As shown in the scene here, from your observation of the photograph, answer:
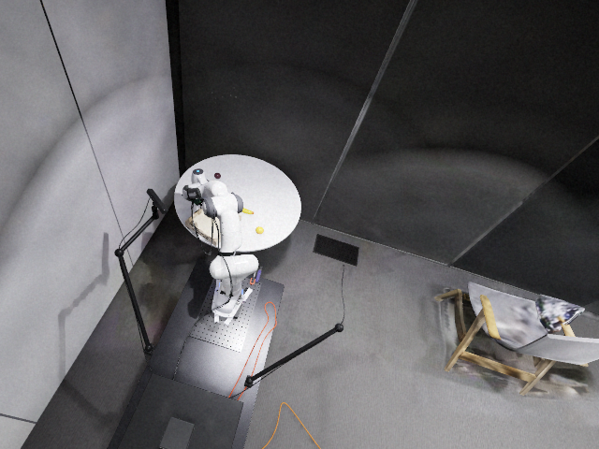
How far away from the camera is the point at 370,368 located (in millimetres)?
2738

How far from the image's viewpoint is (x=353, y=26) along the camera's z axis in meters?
2.008

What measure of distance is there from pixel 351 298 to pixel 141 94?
2424mm

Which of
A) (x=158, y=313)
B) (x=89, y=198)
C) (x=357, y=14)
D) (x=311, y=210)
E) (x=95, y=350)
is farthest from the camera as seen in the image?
(x=311, y=210)

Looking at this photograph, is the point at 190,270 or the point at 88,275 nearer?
the point at 88,275

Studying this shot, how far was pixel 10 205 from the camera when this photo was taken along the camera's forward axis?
1.262 metres

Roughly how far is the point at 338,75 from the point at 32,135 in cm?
182.7

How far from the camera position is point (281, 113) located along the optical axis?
100.93 inches

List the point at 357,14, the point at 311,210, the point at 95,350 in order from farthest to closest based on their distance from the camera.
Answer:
the point at 311,210
the point at 95,350
the point at 357,14

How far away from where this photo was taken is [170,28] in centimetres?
213.6

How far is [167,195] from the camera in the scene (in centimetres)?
300.7

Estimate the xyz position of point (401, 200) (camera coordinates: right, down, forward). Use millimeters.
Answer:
(938, -220, 3025)

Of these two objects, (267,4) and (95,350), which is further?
(95,350)

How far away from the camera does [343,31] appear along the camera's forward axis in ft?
6.684

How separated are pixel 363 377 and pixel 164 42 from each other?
2.933 m

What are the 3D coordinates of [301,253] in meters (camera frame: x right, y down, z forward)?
(0.017, 0.300, 3.253)

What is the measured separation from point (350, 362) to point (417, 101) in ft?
6.894

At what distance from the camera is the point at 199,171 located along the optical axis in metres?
1.966

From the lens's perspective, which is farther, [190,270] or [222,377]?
[190,270]

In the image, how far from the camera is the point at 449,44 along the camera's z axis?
6.556 ft

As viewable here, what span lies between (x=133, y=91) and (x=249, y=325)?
1.600m

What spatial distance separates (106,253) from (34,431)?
119.2 cm

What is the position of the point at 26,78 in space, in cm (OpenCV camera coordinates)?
(-105.5, -56.6, 116.3)
